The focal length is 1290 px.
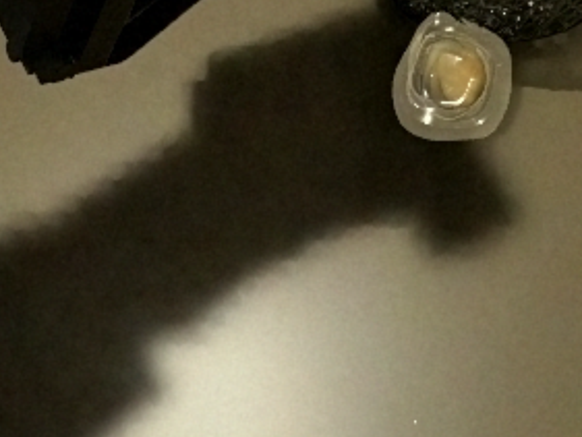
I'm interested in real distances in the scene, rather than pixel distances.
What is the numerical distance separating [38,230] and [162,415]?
0.096 metres

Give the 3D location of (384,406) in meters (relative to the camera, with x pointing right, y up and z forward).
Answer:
(0.038, -0.076, 0.523)

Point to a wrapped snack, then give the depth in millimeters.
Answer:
(452, 67), 520 millimeters

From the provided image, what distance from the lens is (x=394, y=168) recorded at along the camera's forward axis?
0.547 meters

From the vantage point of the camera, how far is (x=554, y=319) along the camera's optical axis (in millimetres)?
524

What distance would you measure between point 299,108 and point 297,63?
0.021m

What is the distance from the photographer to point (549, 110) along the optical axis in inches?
21.48

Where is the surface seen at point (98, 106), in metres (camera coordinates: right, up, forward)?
(-0.084, 0.049, 0.568)

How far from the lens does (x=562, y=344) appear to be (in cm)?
52.1

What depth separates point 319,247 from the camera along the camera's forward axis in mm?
542

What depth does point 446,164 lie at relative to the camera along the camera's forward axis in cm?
54.5

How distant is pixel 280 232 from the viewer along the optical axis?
546 mm

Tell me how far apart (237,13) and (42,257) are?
0.444 ft

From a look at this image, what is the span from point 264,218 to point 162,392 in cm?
8.3

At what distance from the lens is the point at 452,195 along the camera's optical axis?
0.541 m
